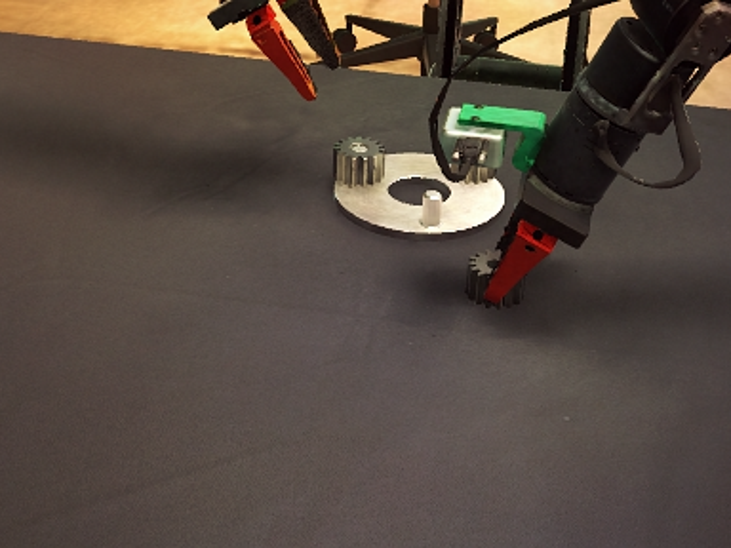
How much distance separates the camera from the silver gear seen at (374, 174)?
111.7 cm.
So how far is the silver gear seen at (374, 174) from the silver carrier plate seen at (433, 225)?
7.9 cm.
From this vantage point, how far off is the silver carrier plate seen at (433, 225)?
106.8 cm.
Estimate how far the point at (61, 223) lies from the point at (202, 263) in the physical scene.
12.6 cm.
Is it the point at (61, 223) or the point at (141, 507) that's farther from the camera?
The point at (61, 223).
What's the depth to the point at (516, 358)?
93.4 cm.
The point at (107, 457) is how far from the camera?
82.5 cm.
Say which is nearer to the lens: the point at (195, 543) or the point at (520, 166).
The point at (195, 543).
